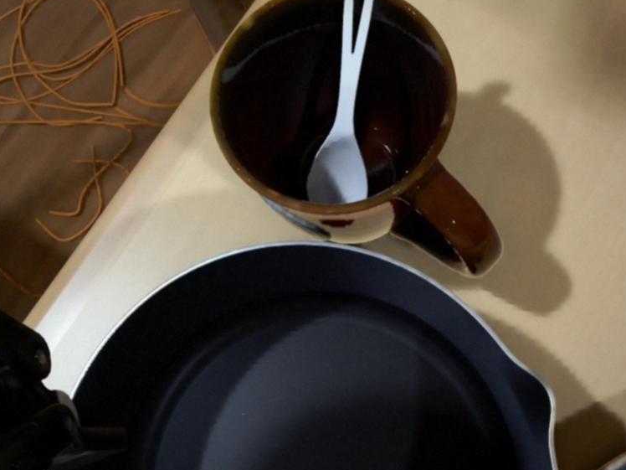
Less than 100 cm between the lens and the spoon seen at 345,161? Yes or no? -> yes
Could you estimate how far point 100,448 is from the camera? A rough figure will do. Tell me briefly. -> The depth of point 100,448 is 23 cm.
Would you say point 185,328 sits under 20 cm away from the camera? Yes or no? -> no
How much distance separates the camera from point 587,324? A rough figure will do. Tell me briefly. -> Point 587,324 has a depth from the camera of 40 cm.
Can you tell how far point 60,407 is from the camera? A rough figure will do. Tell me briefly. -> Point 60,407 sits 22 cm from the camera.
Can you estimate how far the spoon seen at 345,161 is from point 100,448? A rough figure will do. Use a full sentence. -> The actual distance between point 100,448 and the spoon seen at 345,161 is close to 21 cm.
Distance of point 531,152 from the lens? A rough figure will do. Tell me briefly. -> By my estimate, point 531,152 is 43 cm from the camera.
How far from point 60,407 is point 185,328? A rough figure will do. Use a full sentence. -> The segment joining point 185,328 and point 60,407 has a length of 18 cm.
